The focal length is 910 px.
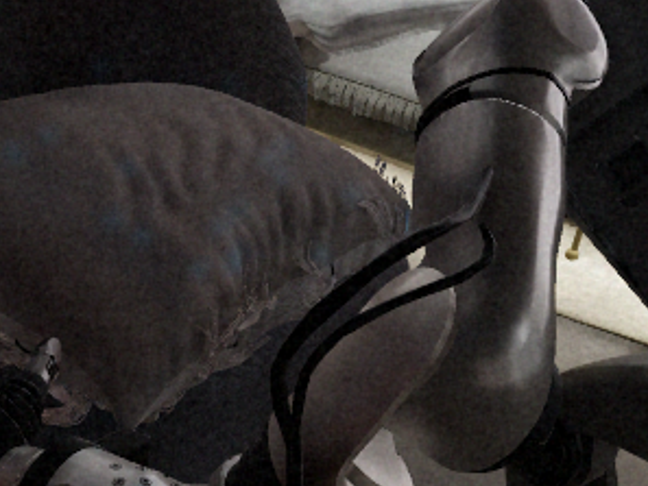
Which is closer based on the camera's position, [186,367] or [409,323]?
[409,323]

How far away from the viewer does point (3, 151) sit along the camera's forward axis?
29.08 inches

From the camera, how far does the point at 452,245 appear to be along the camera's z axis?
0.372 meters

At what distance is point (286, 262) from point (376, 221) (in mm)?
114

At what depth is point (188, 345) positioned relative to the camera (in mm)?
635

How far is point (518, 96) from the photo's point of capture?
410 mm

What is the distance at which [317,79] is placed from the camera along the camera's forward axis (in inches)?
76.75

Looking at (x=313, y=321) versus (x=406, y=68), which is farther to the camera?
(x=406, y=68)

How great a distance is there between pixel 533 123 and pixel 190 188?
14.88 inches

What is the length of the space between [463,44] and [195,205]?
324 millimetres

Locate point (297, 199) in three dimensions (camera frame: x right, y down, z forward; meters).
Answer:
(-0.022, -0.037, 0.778)

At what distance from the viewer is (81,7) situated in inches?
44.55

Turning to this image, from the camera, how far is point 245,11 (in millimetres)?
1066

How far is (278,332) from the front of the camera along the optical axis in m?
0.884

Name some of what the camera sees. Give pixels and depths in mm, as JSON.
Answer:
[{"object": "fringed cushion", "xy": [166, 221], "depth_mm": 687}]

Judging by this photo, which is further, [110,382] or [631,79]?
[110,382]

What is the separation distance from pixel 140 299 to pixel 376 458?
30.3cm

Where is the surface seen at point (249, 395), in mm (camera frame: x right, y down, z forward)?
(-70, 142, 863)
